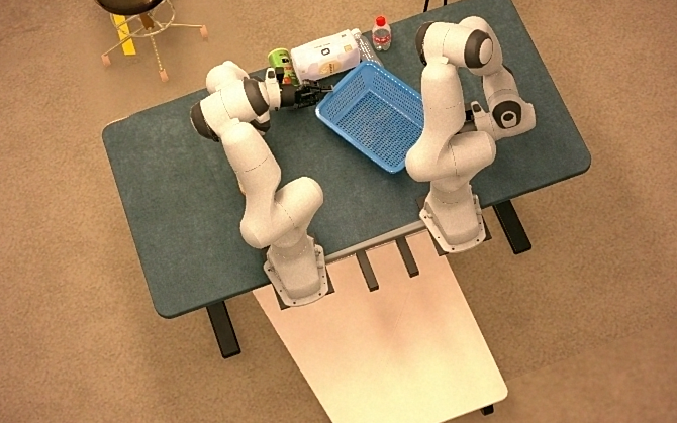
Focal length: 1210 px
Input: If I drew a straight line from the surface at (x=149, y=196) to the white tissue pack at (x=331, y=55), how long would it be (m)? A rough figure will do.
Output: Approx. 0.7 m
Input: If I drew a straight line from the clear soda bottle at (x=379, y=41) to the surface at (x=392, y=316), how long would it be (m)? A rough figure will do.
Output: Approx. 0.9 m
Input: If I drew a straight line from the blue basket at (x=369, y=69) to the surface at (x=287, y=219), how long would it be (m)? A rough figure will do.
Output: Approx. 0.7 m
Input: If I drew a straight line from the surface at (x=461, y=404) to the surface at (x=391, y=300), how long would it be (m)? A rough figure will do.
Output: Approx. 0.4 m
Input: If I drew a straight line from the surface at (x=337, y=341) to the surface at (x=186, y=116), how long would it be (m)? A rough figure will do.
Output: Approx. 0.9 m
